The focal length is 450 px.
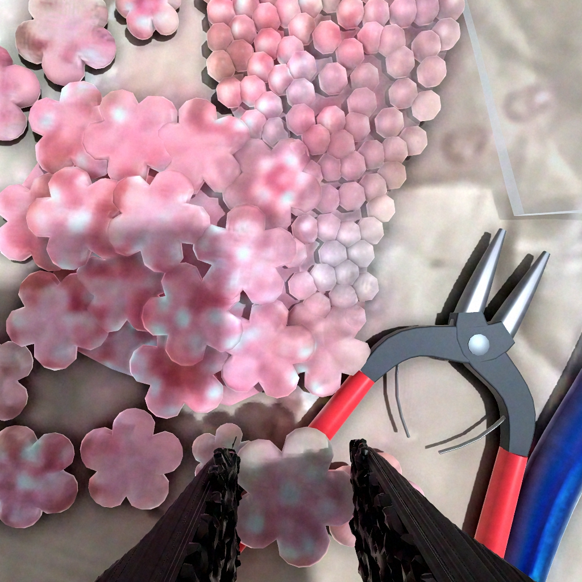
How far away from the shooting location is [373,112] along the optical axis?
0.429 feet

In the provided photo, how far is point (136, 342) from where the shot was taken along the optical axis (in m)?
0.129

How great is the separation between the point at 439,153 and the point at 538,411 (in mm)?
82

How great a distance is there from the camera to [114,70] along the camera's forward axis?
0.441 ft

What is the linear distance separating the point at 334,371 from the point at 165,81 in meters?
0.098

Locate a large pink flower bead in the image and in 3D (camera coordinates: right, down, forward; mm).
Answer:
(287, 479), at (-1, 40, 96)

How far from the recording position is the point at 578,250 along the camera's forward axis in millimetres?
135

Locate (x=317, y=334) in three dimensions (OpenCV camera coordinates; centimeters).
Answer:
(0.7, 1.2, 12.5)

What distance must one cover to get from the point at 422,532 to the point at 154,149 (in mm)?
106

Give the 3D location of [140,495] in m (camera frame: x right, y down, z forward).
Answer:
(-0.041, 0.055, 0.123)

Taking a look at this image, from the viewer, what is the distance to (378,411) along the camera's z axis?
0.133 meters

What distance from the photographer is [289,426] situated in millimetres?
132

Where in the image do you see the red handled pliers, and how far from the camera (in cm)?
[517, 414], 12.6 cm

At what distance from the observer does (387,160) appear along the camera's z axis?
12.7cm

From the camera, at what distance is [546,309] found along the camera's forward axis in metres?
0.135

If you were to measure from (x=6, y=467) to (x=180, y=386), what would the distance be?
5.3 cm
